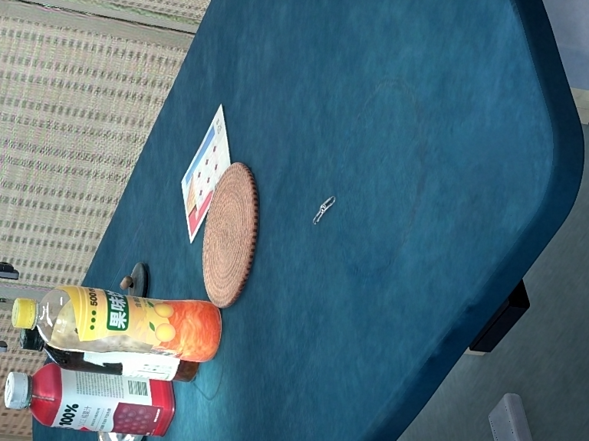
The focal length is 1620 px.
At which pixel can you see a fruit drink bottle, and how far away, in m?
(101,330), 1.664 m

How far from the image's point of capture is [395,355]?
4.320 feet

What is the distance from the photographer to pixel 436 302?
4.132ft

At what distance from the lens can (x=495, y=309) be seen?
122.0 centimetres

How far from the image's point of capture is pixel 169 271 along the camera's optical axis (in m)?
1.92

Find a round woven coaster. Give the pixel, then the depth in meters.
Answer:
[226,285], 1.702 meters

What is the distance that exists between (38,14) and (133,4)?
0.423ft

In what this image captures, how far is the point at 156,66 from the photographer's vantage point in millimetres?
2283

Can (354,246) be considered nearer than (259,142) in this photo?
Yes

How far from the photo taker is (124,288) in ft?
6.58

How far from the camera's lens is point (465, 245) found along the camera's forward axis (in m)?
1.23

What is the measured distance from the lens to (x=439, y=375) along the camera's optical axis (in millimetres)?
1283

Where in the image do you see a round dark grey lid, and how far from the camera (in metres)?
(136, 282), 1.997 metres

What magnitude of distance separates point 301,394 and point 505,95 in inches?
16.41

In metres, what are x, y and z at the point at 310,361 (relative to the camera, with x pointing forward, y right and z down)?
(1.482, 0.014, 0.130)

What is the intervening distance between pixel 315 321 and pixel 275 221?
0.16 meters

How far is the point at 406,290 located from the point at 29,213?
1.14 meters

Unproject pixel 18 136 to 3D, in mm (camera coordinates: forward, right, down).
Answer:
(2286, -390, -119)

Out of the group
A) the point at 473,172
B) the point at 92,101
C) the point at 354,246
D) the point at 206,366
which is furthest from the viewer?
the point at 92,101

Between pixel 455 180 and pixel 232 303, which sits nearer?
pixel 455 180
